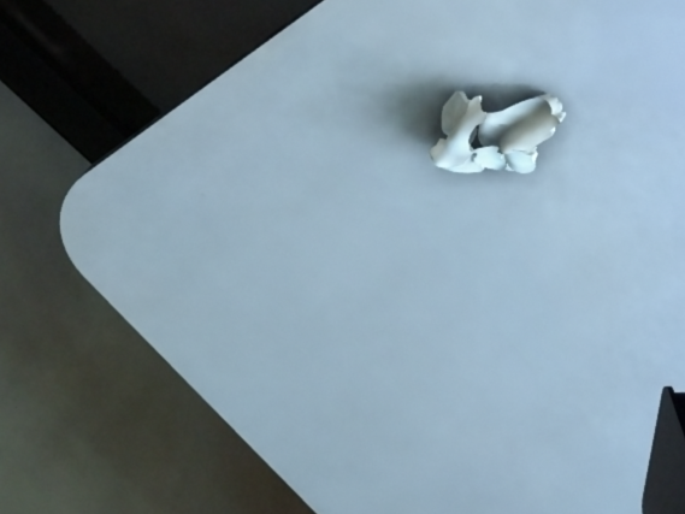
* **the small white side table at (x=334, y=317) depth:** 23.6 inches
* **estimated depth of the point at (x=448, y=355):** 23.8 inches
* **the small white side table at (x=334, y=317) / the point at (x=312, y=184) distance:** 3.0 inches
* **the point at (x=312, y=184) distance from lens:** 22.3 inches
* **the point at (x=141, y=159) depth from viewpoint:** 22.4 inches
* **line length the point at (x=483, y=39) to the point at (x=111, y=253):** 8.5 inches
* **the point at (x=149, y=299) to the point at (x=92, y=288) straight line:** 17.5 inches
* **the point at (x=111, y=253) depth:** 23.5 inches
